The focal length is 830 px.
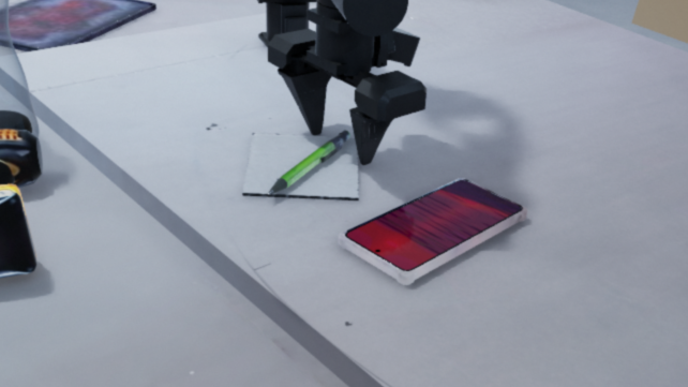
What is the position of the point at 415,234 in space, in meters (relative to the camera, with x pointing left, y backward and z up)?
(-0.062, -0.714, -0.035)

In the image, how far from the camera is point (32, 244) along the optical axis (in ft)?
2.30

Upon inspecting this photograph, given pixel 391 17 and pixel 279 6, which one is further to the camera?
pixel 279 6

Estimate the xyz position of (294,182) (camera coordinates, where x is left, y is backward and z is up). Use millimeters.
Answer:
(47, -802, 10)

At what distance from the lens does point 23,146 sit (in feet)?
2.64

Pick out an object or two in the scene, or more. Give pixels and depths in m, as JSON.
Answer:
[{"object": "smartphone", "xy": [395, 250], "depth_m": 0.691}, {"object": "green pencil", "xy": [310, 160], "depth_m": 0.820}]

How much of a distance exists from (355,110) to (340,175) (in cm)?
6.8

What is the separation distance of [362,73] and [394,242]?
0.19 metres

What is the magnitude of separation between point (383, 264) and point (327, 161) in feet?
0.65

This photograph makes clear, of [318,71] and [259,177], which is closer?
[259,177]

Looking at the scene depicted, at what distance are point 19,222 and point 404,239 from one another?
1.019ft

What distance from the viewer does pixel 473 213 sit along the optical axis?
74.9cm

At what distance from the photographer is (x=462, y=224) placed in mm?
732

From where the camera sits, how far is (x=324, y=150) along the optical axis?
84.2cm

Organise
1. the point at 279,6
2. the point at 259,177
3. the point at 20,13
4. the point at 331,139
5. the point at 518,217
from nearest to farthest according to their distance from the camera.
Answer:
the point at 518,217 < the point at 259,177 < the point at 331,139 < the point at 279,6 < the point at 20,13

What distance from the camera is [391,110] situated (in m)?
0.76

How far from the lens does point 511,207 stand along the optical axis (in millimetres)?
763

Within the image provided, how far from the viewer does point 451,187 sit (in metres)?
0.79
